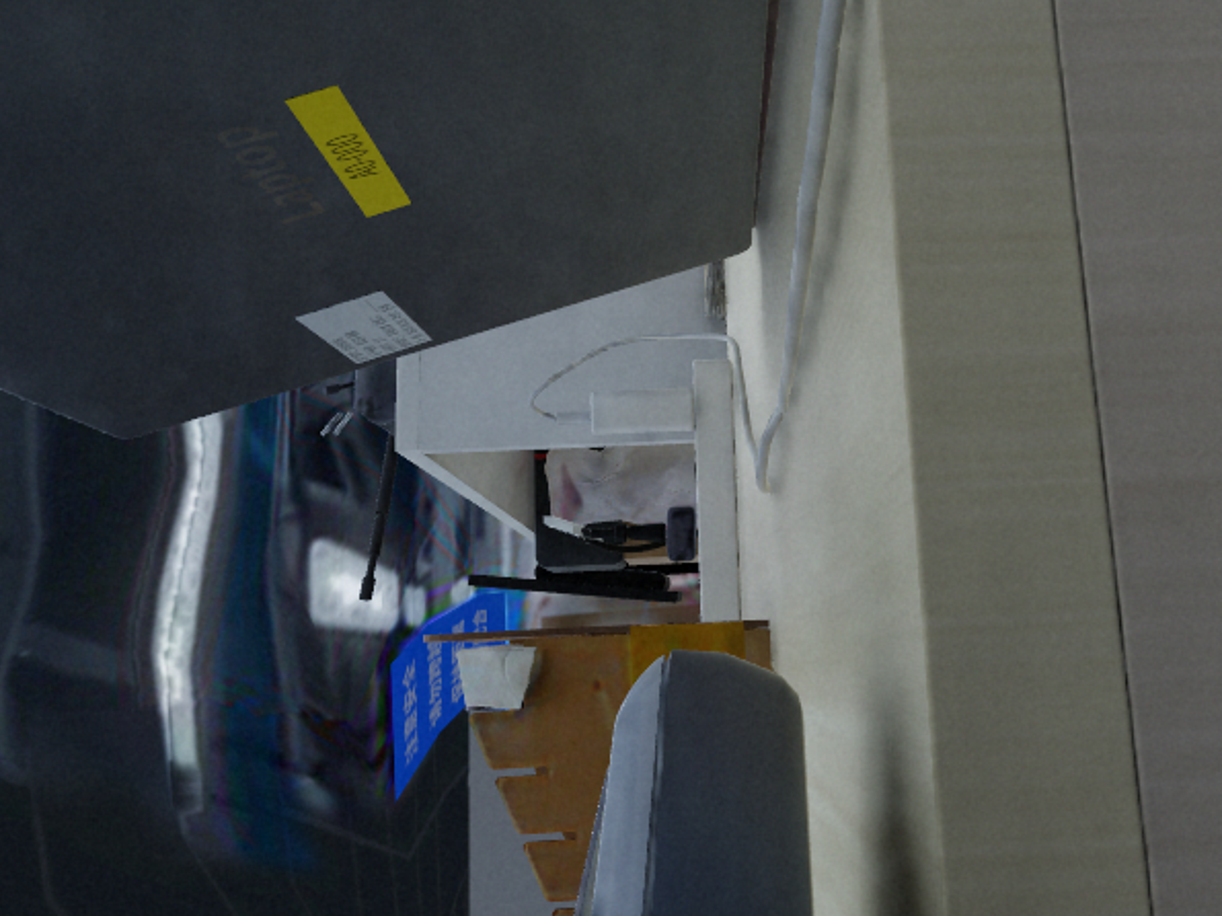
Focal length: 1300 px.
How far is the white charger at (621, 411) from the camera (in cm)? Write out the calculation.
Actual size ≈ 9.4 cm
Edges: (556, 414), (694, 408)
Apparent size = √((694 − 556)² + (414 − 408)²) = 138 px
Distance from the camera = focal length × actual size ÷ apparent size = 1300 × 9.4 ÷ 138 = 88.6 cm
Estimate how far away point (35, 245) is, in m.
0.320
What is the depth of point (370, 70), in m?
0.294
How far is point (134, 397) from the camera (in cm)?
44.1
